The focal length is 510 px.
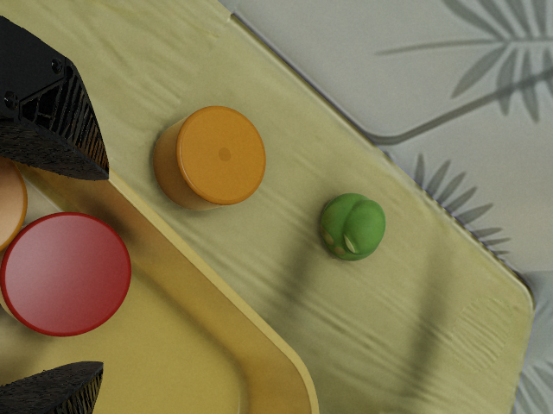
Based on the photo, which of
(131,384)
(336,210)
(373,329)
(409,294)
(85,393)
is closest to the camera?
(85,393)

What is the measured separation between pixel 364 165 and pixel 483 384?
22.0cm

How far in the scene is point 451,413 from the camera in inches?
16.05

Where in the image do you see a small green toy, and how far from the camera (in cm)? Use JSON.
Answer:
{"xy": [349, 236], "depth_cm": 32.9}

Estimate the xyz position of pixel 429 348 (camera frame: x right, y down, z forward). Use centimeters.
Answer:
(12.1, 11.1, 40.1)

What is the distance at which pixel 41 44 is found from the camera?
137mm

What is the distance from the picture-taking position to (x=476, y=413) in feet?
1.39

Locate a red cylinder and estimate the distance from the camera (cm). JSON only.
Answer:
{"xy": [58, 280], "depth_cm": 21.8}

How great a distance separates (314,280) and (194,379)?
0.340ft

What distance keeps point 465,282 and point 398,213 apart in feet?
0.31

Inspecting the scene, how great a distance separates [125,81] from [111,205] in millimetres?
89

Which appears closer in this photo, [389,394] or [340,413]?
[340,413]

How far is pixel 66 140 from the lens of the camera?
14.9 centimetres

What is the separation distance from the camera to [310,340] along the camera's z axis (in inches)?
13.30

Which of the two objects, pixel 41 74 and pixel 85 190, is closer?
pixel 41 74

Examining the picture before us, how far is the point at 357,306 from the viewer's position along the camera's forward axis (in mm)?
363

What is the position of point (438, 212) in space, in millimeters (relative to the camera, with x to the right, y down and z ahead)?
(134, 5, 423)

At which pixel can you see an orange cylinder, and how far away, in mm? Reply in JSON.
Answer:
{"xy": [193, 159], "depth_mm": 262}

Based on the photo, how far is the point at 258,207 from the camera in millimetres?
325

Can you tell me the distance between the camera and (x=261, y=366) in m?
0.28
